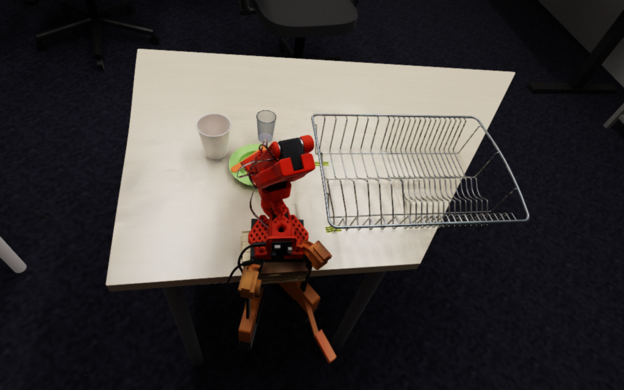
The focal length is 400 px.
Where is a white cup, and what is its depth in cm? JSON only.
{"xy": [211, 125], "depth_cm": 89.1}
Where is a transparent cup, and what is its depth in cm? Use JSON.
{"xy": [270, 118], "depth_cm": 94.1}
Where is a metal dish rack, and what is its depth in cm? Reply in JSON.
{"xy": [347, 227], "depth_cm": 72.5}
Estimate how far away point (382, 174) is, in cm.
94.2
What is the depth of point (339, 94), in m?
1.11
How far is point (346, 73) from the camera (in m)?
1.18
